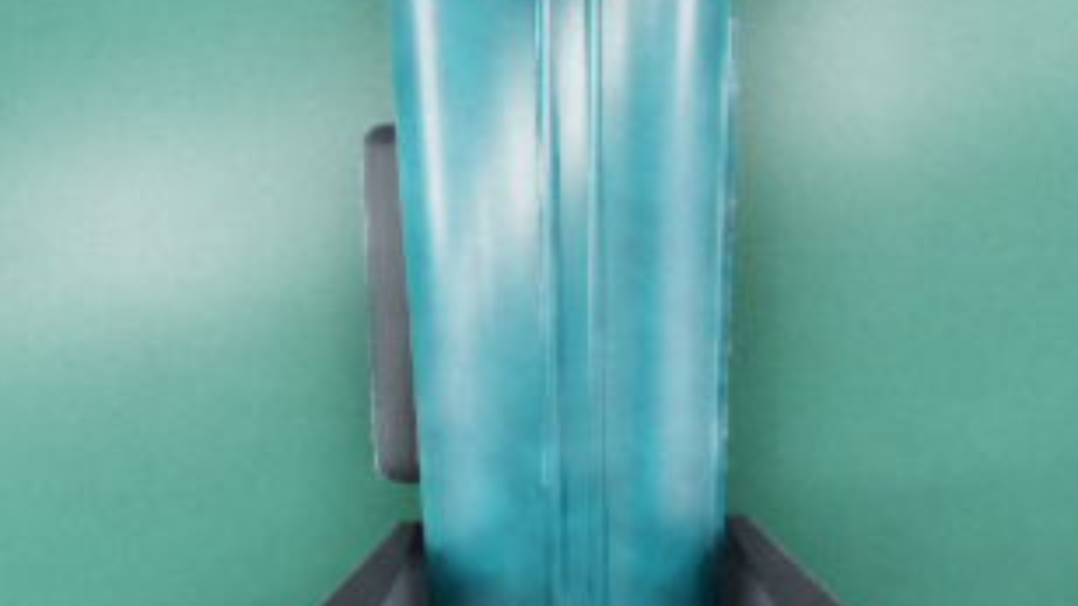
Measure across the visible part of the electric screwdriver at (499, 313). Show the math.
True size ≈ 4.3 cm
Edge pixels: (367, 310), (727, 319)
Apparent size = √((727 − 367)² + (319 − 310)²) = 360 px
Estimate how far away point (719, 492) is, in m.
0.10
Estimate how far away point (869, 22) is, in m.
0.12
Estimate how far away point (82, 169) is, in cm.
12.3
